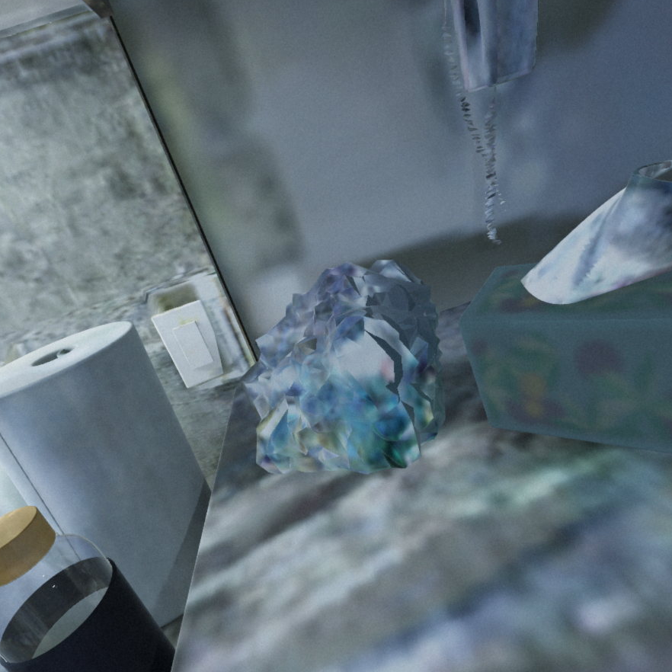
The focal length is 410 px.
Which one is deeper in the image, pixel (3, 554) or the hanging bluish-grey fixture seen at (516, 41)? The hanging bluish-grey fixture seen at (516, 41)
Can you tell how far pixel (33, 664) is from the camera? Around 10 inches
Compute the norm of the vector from pixel (331, 366) to the hanging bluish-grey fixture seen at (516, 41). Around 17 inches
Pixel (161, 447) — depth? Around 16 inches
I need to know which of pixel (331, 366) and pixel (437, 356) is farther from the camera. Pixel (437, 356)
